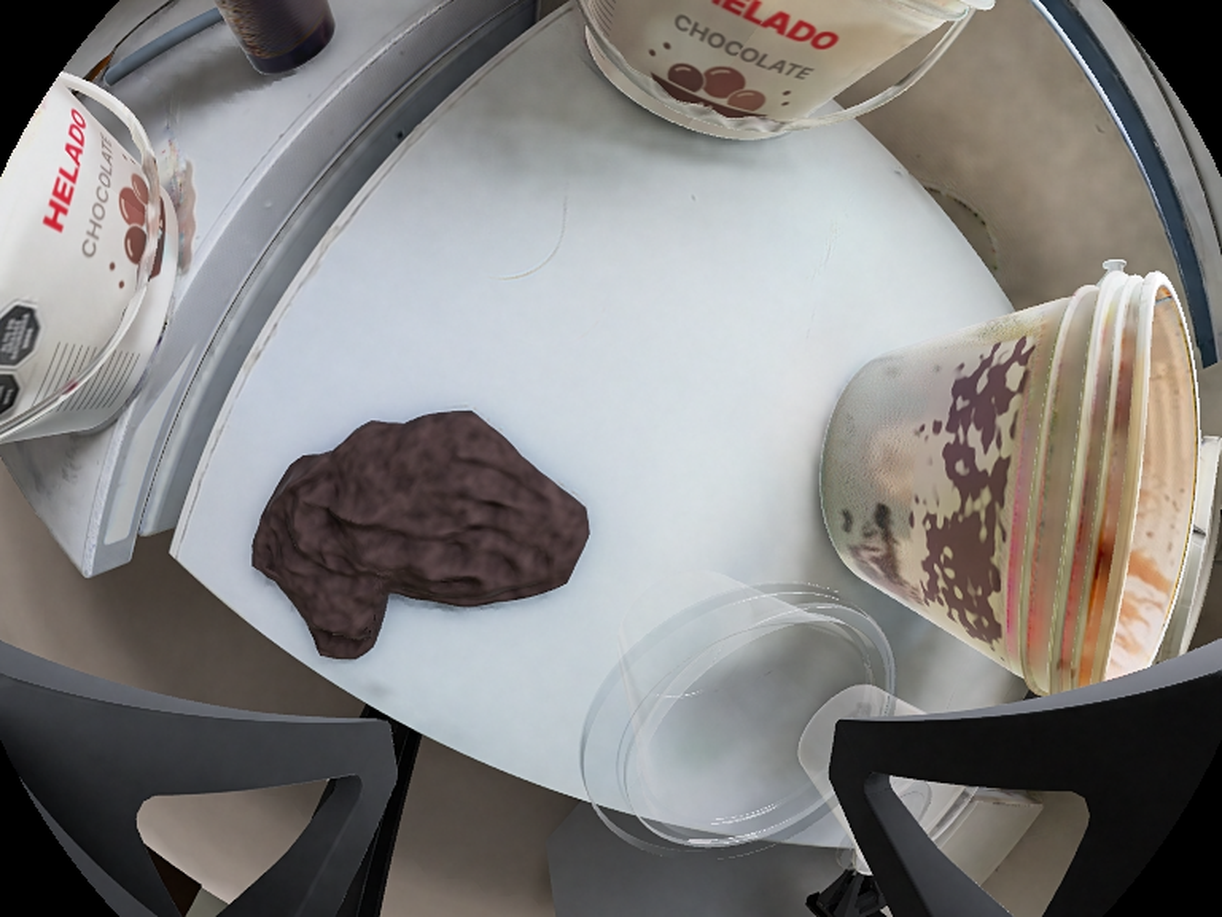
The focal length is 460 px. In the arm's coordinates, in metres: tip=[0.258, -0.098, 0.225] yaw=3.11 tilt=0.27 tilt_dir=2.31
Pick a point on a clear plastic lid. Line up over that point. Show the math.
Clear plastic lid: pixel (761, 709)
Spot straight below the gripper: (555, 561)
Gap right in the picture ≈ 0.061 m
Gap up in the picture ≈ -0.030 m
Picture right, in the arm's axes = (cos(yaw), sin(yaw)) = (cos(3.11), sin(3.11)) = (-1.000, 0.032)
Picture up, in the arm's axes = (-sin(yaw), cos(yaw)) = (-0.032, -1.000)
Move = gap right * picture right + gap up * picture up = 0.061 * (-1.000, 0.032) + (-0.030) * (-0.032, -1.000) = (-0.060, 0.032) m
Goal = tip + move = (0.258, -0.098) + (-0.060, 0.032) = (0.198, -0.066) m
Distance to move = sqrt((-0.060)^2 + 0.032^2) = 0.068 m
Lined up already (within 0.02 m)? 0.068 >= 0.02, so no
